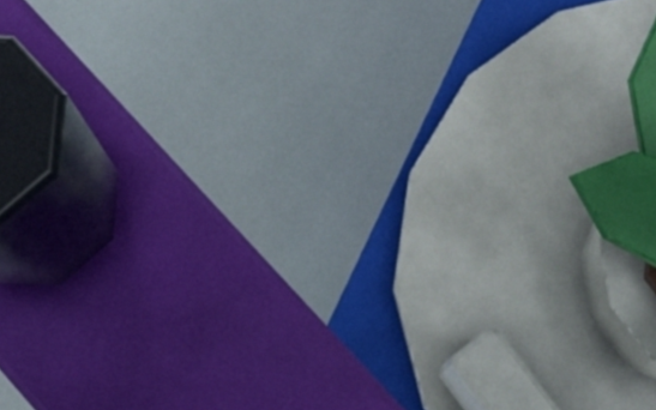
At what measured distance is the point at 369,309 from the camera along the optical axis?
0.773 ft

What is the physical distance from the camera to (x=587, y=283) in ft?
0.76

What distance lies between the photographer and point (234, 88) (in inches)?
14.91

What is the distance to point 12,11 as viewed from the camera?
0.14 metres

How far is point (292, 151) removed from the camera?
375mm

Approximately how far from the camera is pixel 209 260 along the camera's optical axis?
134mm

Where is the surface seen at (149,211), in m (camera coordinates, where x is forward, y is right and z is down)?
(0.135, -0.018, 0.001)

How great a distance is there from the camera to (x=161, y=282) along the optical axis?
0.438ft

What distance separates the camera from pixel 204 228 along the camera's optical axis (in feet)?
0.44

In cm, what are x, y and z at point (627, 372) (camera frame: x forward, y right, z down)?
(23.0, 5.1, 2.8)

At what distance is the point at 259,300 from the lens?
0.437ft

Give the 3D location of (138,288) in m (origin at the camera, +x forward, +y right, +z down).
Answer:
(0.133, -0.019, 0.008)
